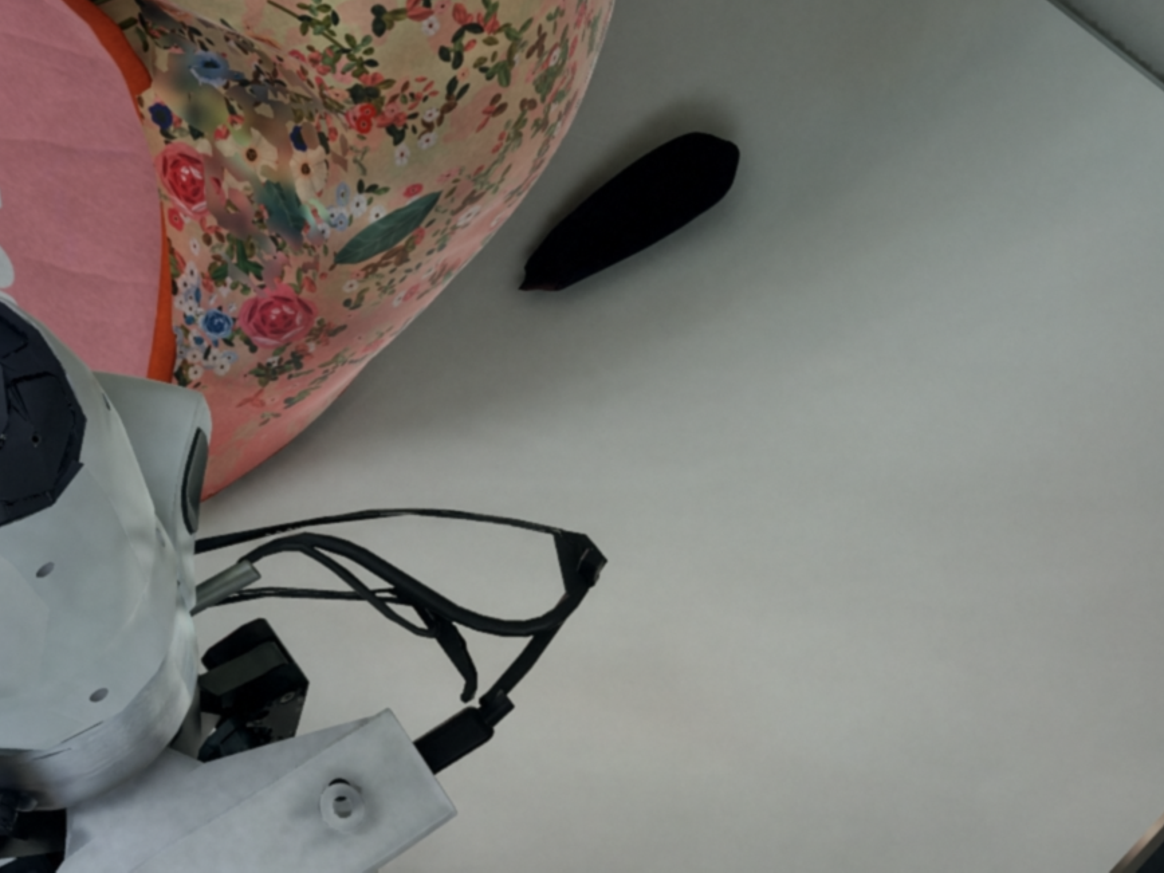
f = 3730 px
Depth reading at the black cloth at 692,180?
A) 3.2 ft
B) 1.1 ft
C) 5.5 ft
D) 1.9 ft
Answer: C
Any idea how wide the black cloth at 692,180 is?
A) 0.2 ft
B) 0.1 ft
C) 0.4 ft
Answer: B
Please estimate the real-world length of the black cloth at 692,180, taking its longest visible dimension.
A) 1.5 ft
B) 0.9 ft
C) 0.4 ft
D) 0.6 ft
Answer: C
